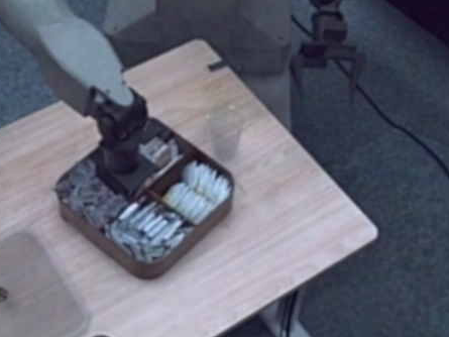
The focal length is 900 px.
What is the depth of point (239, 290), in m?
1.58
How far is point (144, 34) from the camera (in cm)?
228.9
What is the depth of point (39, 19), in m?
1.37
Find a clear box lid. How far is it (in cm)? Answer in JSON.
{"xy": [2, 299], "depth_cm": 151.0}
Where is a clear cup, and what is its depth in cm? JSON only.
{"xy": [225, 119], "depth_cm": 173.6}
